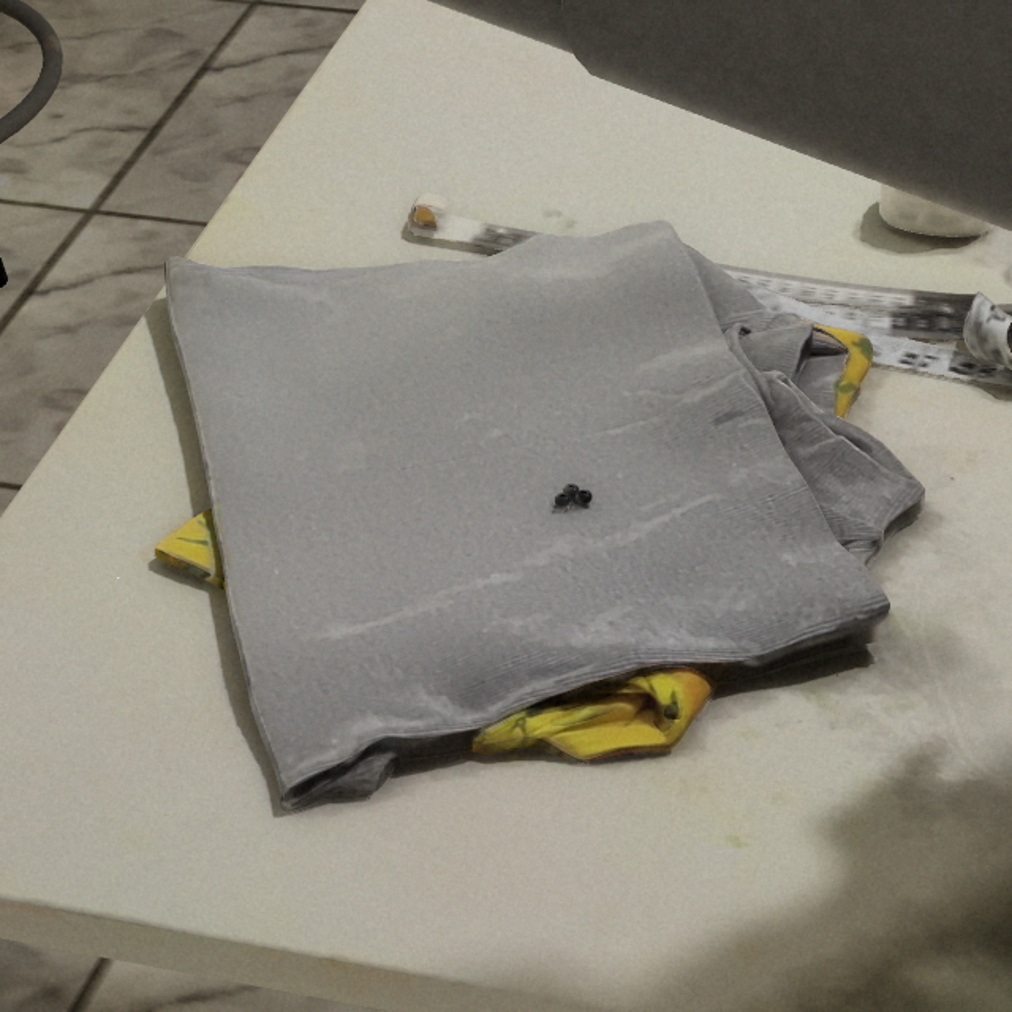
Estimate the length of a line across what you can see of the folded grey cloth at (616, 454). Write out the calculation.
True size: about 25.0 cm
Edges: (216, 537), (833, 410)
Size in the image = sqrt((833 - 216)^2 + (537 - 410)^2) = 630 px
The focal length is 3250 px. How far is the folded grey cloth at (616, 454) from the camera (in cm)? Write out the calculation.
Depth = focal length * true size / size in the image = 3250 * 25.0 / 630 = 129.0 cm
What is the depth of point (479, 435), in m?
1.317
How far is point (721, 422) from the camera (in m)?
1.300
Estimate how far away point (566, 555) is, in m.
1.248
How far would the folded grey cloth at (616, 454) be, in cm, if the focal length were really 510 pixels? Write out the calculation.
Depth = focal length * true size / size in the image = 510 * 25.0 / 630 = 20.2 cm
